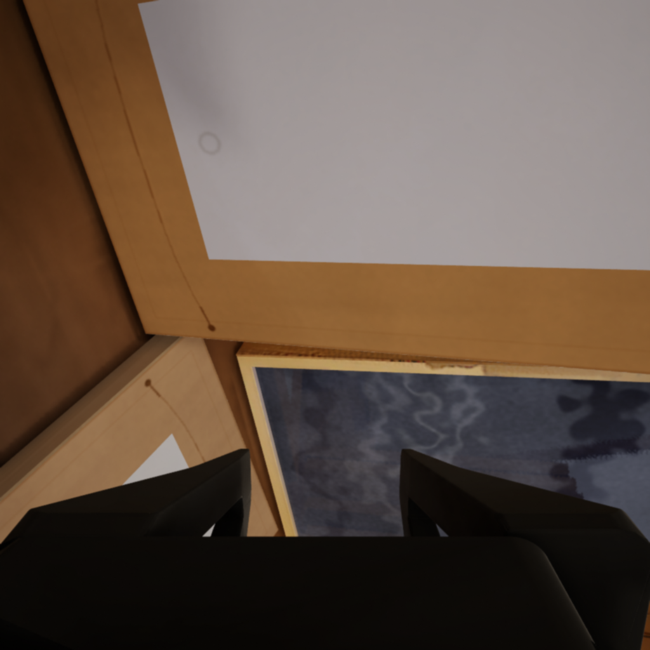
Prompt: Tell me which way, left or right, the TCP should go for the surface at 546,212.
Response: right

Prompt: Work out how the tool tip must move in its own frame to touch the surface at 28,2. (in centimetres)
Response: left: 12.5 centimeters; up: 14.2 centimeters; forward: 13.9 centimeters

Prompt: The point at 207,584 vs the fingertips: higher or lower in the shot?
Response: lower

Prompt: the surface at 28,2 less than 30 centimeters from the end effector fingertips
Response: yes

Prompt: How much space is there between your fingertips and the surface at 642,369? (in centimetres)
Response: 16.2 centimeters

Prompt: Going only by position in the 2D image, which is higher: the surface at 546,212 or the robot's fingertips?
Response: the surface at 546,212

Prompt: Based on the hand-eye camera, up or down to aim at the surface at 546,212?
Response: up

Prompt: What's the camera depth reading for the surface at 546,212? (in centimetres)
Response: 22.4 centimeters

